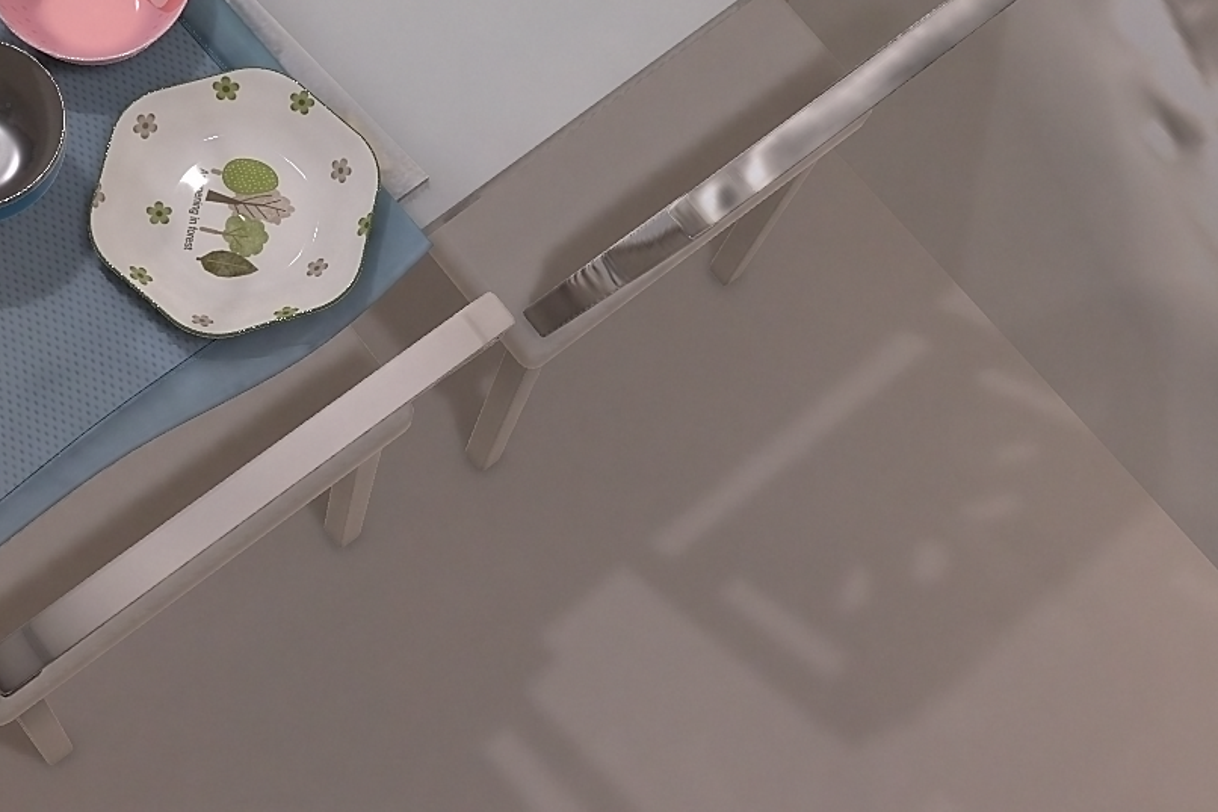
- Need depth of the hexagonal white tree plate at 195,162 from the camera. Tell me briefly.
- Looking through the camera, the hexagonal white tree plate at 195,162 is about 1.40 m away.
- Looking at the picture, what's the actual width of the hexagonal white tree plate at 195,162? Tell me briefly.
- The hexagonal white tree plate at 195,162 measures 0.20 m across.
